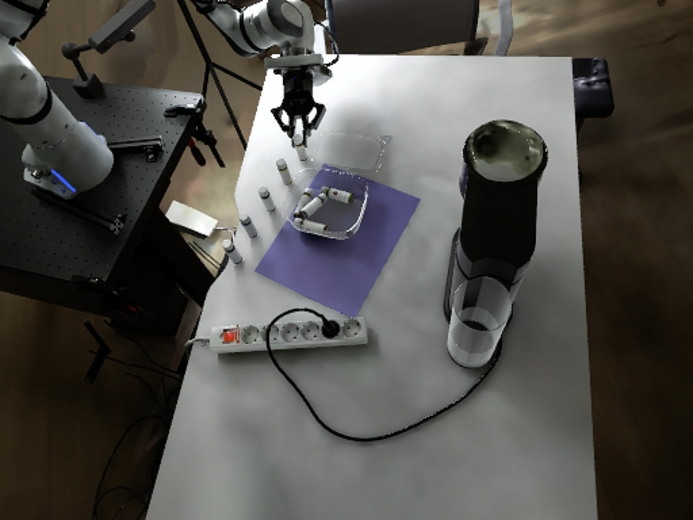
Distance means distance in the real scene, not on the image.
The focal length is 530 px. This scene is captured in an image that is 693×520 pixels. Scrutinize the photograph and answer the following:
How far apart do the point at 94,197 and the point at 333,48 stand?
0.842m

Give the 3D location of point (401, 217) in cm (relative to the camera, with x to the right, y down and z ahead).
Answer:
(12.5, -9.7, 121.1)

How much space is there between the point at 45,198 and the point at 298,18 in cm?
74.8

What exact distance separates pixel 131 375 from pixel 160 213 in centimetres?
74.0

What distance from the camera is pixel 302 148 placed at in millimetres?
1272

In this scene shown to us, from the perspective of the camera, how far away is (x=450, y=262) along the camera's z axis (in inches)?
44.80

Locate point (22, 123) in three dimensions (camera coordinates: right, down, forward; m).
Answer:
(-0.649, -0.272, 1.065)

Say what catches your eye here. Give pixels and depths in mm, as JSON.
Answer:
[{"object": "white power strip", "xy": [279, 340], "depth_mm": 1072}, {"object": "black stand", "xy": [210, 67], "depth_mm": 1871}, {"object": "black coffee machine", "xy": [500, 226], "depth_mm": 845}, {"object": "clear plastic lid", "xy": [363, 153], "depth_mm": 1276}]

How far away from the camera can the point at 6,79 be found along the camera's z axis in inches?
36.50

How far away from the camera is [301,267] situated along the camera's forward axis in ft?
3.887

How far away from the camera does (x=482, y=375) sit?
1.025m

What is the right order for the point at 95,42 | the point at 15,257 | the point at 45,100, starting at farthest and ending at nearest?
the point at 15,257 → the point at 95,42 → the point at 45,100

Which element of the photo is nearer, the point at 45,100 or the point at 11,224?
the point at 45,100

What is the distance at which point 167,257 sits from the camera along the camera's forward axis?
4.970 feet

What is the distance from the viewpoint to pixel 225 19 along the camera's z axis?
1.226 meters

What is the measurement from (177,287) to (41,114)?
1.019 m

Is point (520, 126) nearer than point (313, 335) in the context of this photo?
Yes

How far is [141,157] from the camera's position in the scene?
1352mm
